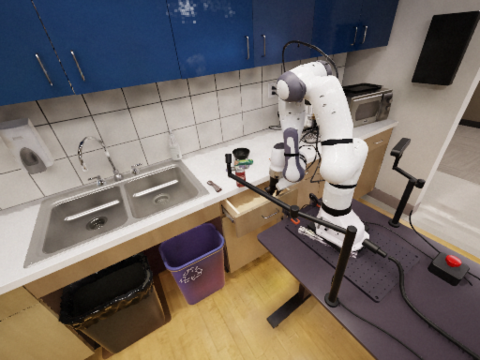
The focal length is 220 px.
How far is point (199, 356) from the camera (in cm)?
130.9
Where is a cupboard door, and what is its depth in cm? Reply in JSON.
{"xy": [376, 17], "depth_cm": 158.5}
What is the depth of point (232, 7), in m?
1.06
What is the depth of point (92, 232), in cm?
122.8
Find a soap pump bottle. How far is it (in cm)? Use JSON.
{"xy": [173, 142], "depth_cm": 153.5}
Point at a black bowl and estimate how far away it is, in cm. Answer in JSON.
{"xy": [238, 154], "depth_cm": 156.0}
